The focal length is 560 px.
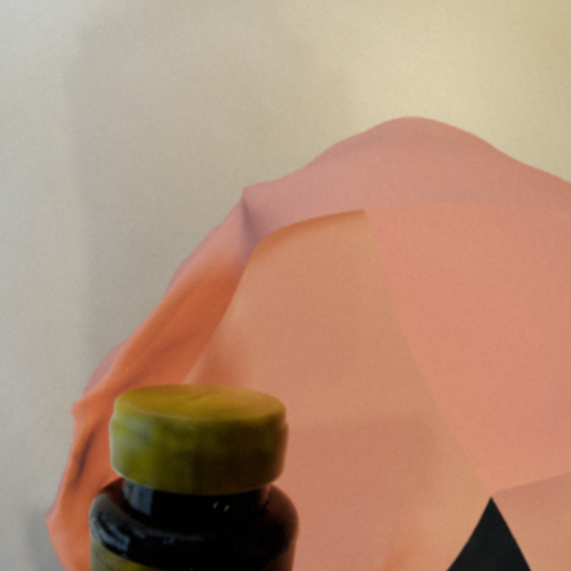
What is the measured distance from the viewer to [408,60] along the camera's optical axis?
21.4 cm

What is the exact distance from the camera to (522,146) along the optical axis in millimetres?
210

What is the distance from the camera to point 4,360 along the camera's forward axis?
10.01 inches

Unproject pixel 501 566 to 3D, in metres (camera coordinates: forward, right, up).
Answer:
(0.049, 0.022, -0.028)

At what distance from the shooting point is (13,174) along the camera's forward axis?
247 mm

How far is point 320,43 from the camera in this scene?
21.9 centimetres

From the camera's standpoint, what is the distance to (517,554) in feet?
0.153

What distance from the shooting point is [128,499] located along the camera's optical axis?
0.372 ft

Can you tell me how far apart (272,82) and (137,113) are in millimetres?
62

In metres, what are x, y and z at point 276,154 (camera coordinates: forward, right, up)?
(0.226, -0.003, 0.053)

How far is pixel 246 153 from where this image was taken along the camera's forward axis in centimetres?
22.8

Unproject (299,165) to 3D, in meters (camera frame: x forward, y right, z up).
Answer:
(0.225, 0.006, 0.048)

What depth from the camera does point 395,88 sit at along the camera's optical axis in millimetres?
216
